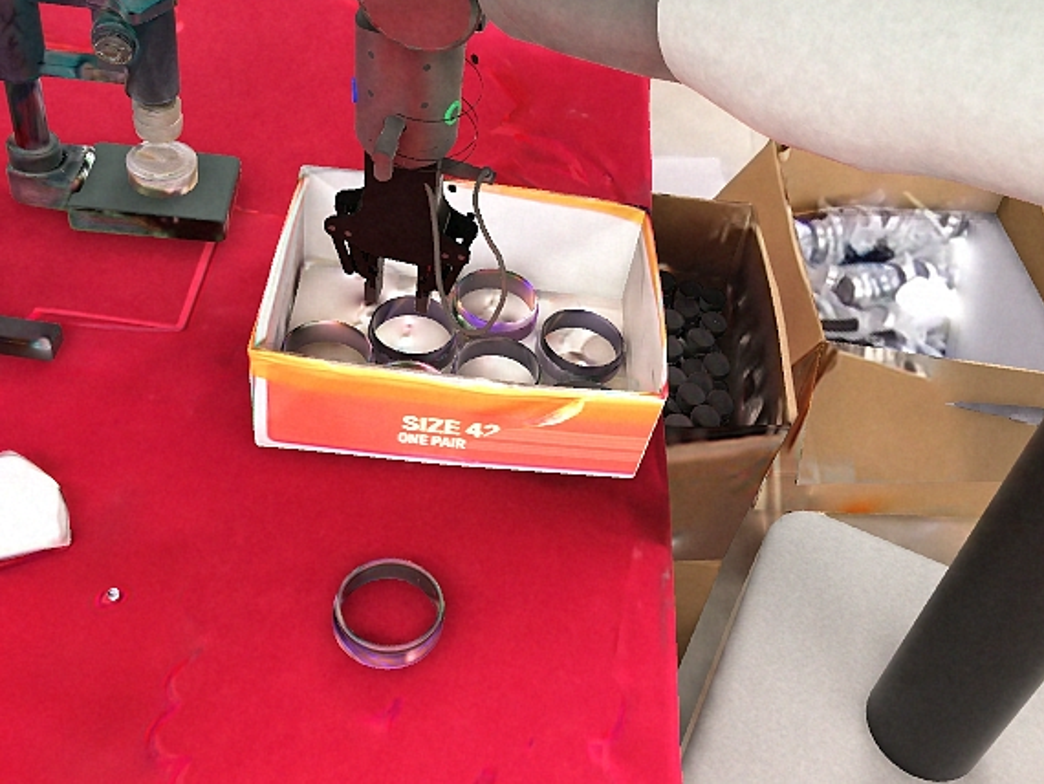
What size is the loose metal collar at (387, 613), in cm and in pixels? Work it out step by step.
True span ≈ 7.2 cm
Edges: (333, 613), (445, 613)
Span in the image = 445 − 333 = 112 px
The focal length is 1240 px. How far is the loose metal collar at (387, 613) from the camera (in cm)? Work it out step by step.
Depth = focal length × true span / span in the image = 1240 × 7.2 / 112 = 79.7 cm
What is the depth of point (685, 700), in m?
1.62
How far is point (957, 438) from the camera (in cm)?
173.7
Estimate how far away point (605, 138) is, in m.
1.27
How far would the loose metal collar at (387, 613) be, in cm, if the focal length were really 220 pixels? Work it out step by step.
Depth = focal length × true span / span in the image = 220 × 7.2 / 112 = 14.1 cm
